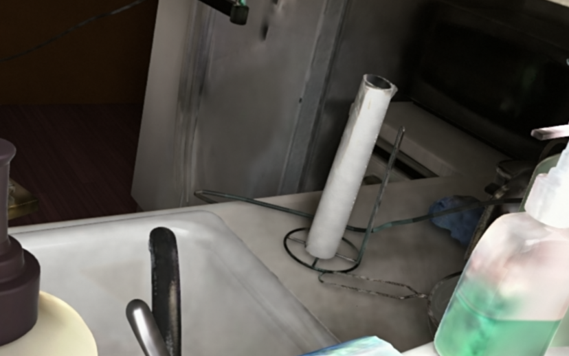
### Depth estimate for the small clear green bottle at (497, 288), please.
0.384 m

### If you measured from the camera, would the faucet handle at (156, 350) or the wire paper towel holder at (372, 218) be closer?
the faucet handle

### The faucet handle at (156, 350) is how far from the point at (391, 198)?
0.827 m

